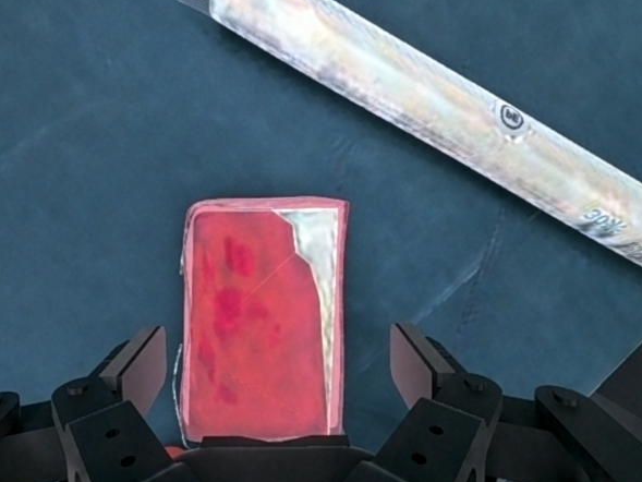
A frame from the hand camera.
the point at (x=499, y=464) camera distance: 100 mm.
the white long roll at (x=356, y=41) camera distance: 162 mm.
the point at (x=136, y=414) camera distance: 75 mm.
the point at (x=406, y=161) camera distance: 214 mm.
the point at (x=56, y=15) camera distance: 162 mm.
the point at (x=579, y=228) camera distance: 219 mm.
